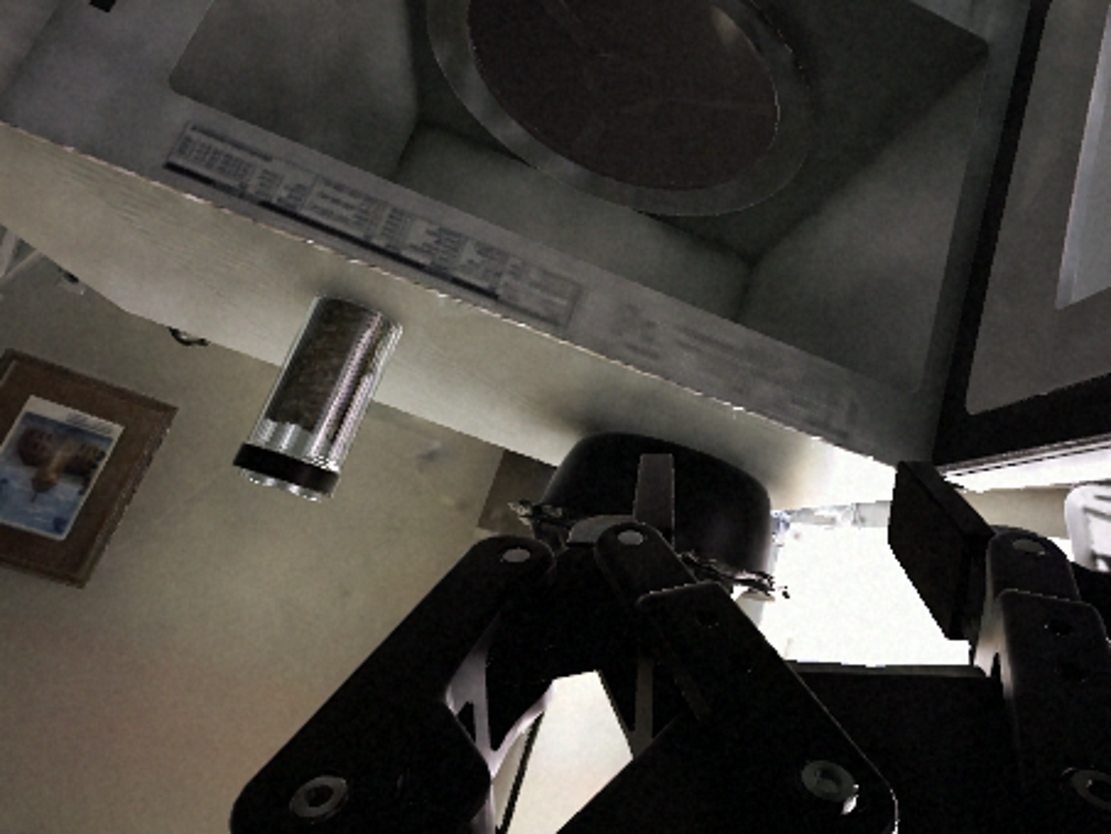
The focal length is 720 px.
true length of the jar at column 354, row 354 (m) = 0.076
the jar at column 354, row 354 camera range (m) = 0.331
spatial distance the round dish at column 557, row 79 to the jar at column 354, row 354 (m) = 0.294
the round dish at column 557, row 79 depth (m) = 0.524
